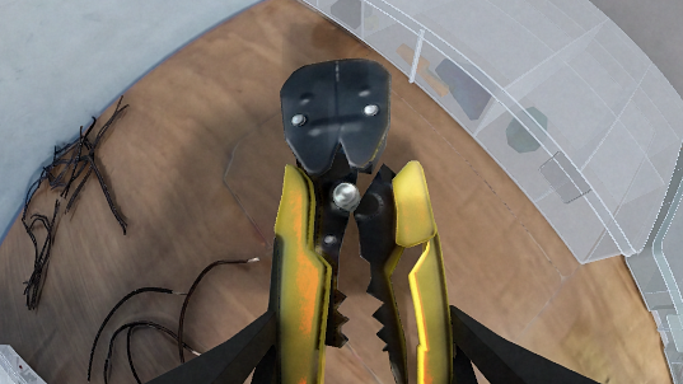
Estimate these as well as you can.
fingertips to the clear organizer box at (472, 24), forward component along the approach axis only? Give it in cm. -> 10.7 cm.
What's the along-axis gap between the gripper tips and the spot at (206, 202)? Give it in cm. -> 8.6 cm.
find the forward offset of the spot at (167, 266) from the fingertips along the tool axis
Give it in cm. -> 5.8 cm.
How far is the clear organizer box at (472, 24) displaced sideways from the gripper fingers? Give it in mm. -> 71 mm right.
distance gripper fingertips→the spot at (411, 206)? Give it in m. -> 0.047 m.
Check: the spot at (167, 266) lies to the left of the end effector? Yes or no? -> Yes.
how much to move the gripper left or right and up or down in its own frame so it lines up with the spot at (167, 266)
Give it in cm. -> 12.8 cm left, then 1.5 cm down.
